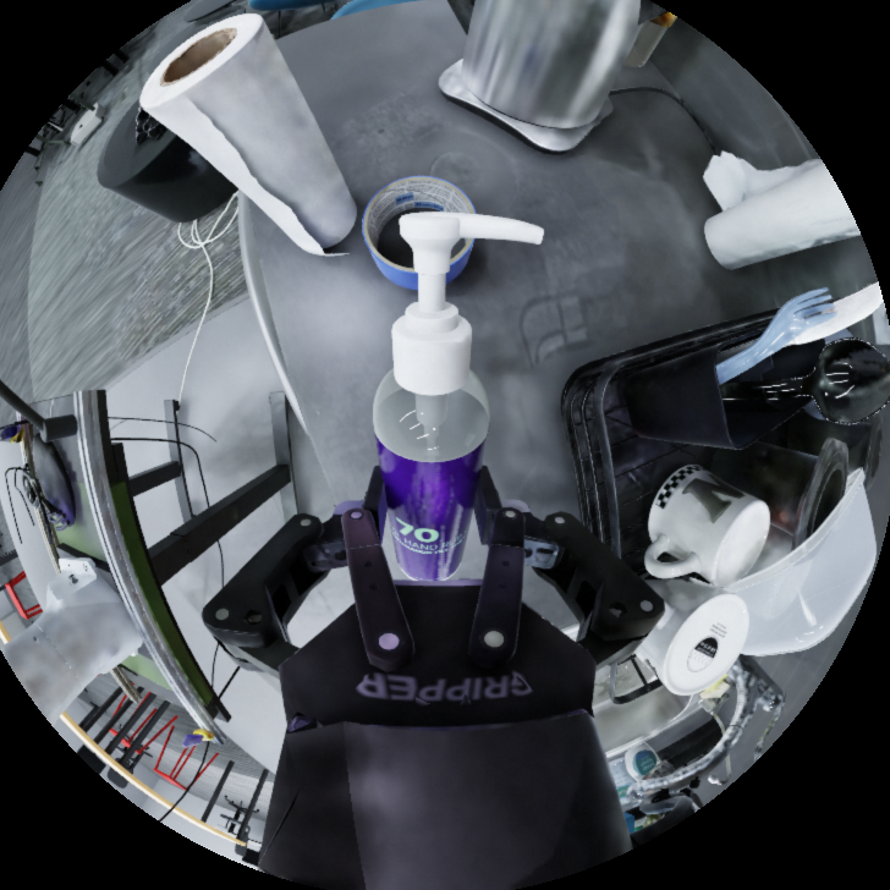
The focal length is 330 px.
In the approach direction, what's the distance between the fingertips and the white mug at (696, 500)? 0.7 cm
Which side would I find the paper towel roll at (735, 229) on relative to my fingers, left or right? Right
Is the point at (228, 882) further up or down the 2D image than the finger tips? Down
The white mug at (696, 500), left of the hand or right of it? Right
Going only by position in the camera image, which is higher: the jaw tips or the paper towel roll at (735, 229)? The paper towel roll at (735, 229)
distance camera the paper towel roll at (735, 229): 18.7 cm
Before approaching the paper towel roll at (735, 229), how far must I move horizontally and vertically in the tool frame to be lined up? Right by 32.2 cm and up by 20.4 cm
